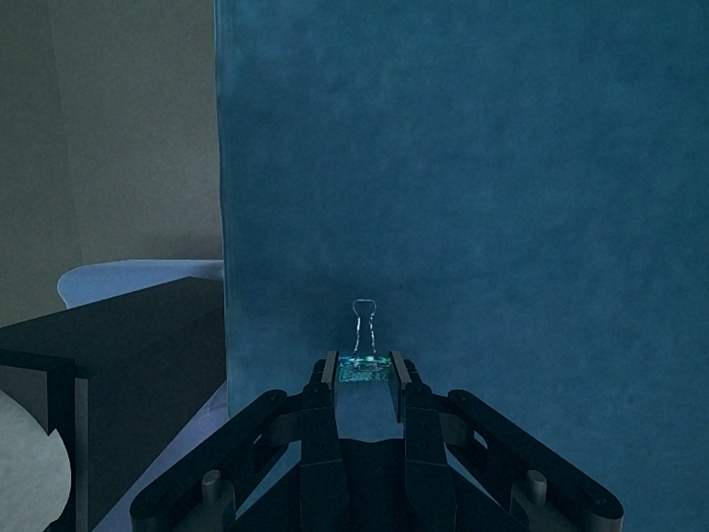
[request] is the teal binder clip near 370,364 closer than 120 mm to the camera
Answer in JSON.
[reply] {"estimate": false}
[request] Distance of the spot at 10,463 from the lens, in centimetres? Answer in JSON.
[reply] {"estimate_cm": 17.0}
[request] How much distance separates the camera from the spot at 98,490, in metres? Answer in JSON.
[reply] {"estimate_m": 0.224}
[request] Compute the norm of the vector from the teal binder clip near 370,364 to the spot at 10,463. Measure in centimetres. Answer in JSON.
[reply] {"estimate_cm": 24.0}
